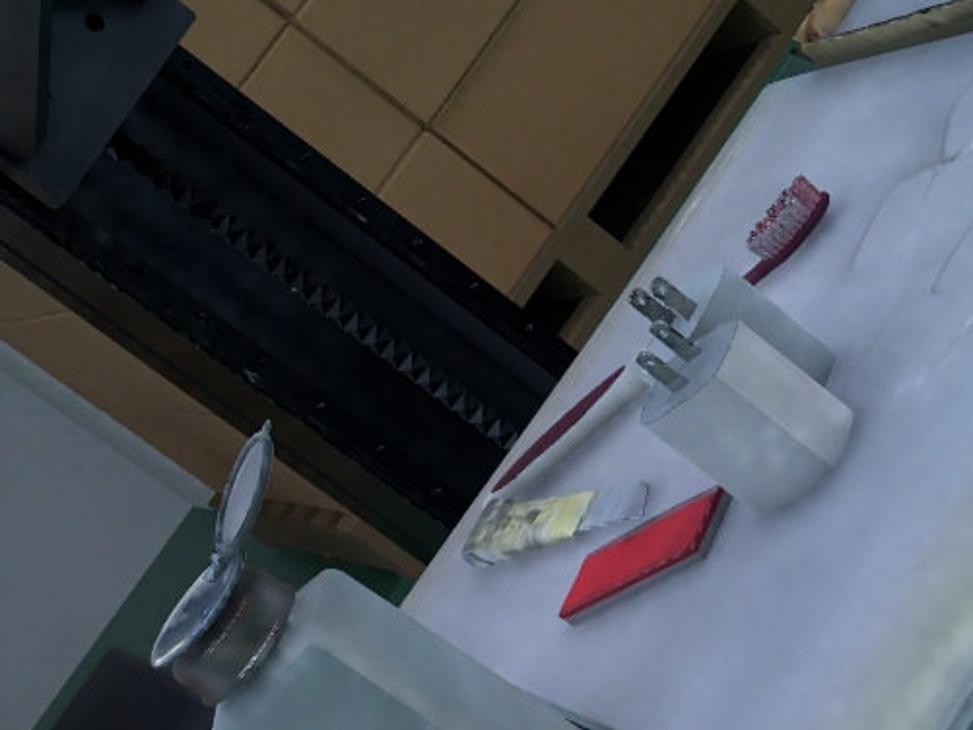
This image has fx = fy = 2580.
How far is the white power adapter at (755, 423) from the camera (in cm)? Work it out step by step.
Real span ≈ 5.9 cm
Opposite edges: (672, 359), (824, 477)
Apparent span = sqrt((824 - 672)^2 + (477 - 359)^2) = 192 px
Distance = focal length * real span / apparent span = 2580 * 5.9 / 192 = 79.3 cm
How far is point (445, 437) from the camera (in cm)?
146.8
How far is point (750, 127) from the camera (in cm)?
103.5
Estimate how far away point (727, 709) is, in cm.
69.4
